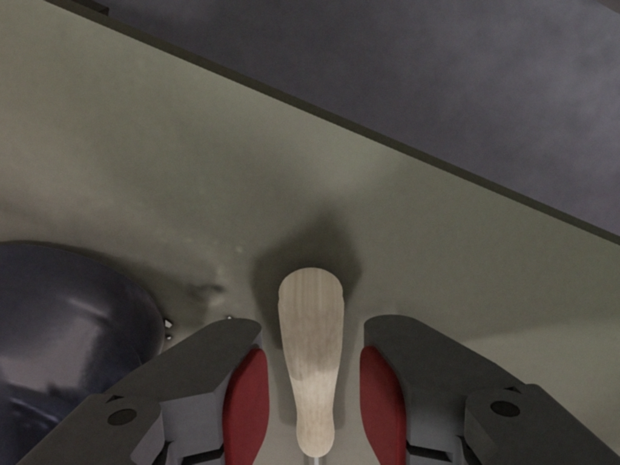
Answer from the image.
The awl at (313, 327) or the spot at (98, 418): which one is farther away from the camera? the awl at (313, 327)
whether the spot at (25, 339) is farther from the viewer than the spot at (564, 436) yes
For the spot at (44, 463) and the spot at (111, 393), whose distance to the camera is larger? the spot at (111, 393)
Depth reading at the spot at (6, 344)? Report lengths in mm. 124 millimeters
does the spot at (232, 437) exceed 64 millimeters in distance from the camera yes
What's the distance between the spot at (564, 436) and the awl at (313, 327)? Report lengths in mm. 77 millimeters
